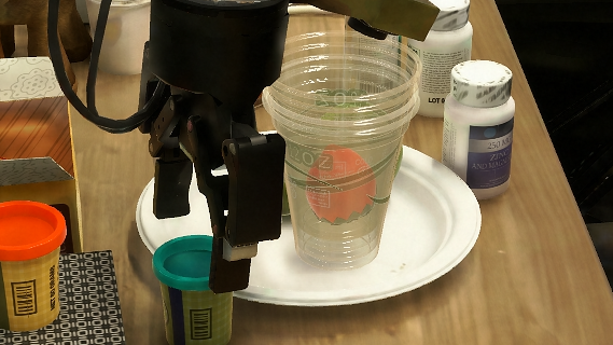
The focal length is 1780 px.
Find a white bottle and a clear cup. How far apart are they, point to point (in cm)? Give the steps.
White bottle: pixel (467, 145), depth ≈ 116.6 cm
Clear cup: pixel (348, 180), depth ≈ 106.0 cm
Gap across the image ≈ 8.6 cm
Depth gap = 116.6 - 106.0 = 10.6 cm
Distance = √(gap across the image² + depth gap²) = √(8.6² + 10.6²) = 13.6 cm
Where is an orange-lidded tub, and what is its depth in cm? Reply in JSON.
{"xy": [21, 281], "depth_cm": 92.8}
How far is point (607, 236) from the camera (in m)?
2.482
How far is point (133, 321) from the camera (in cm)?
106.4
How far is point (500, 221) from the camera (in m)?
1.163
